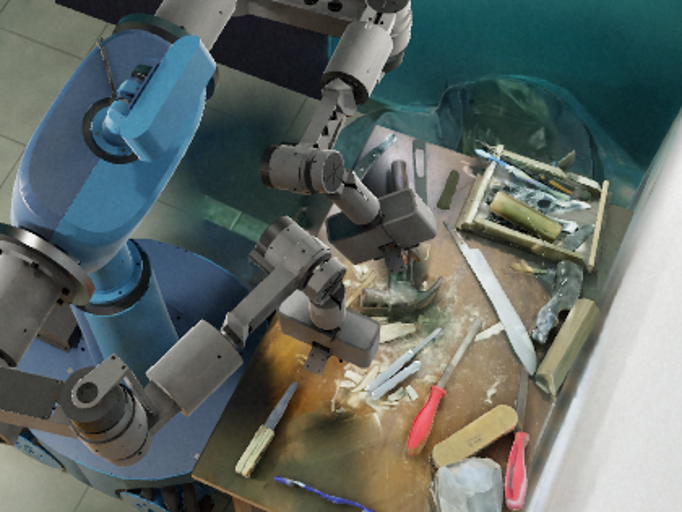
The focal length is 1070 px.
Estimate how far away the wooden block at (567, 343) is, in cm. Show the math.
True span ≈ 15.9 cm
Edge pixels: (544, 386), (592, 300)
Apparent span = sqrt((592 - 544)^2 + (386 - 300)^2) = 98 px
Depth = focal length * true span / apparent span = 1070 * 15.9 / 98 = 173.6 cm
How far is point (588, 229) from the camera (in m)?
1.746
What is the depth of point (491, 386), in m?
1.669
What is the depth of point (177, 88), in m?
1.216
